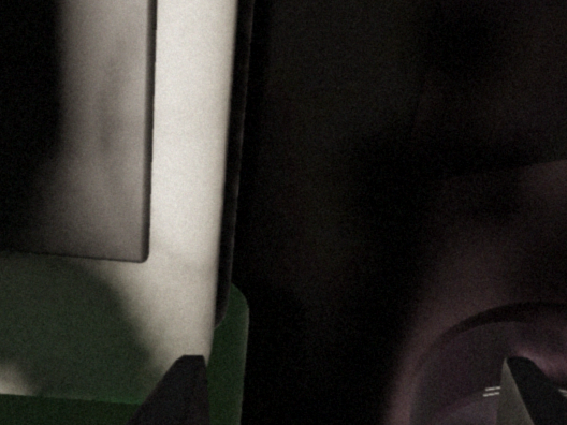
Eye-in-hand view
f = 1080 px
> What depth does the camera see the spot at (126, 413) at? [mm]
725 mm.
> Where along the depth axis is the spot at (243, 98), counting from the camera? [mm]
675 mm.
> Compare the depth of the spot at (203, 27) and the spot at (54, 392). Which is farther?
The spot at (54, 392).
> Report the depth value at the spot at (230, 397). [mm]
759 mm.
> Give me the range from the camera to the spot at (549, 101). [mm]
768 mm.
> Give the depth of the spot at (84, 387) relative to the camera. [mm]
679 mm.
> How far is the spot at (54, 392) from the spot at (84, 387)? [mm]
21 mm.
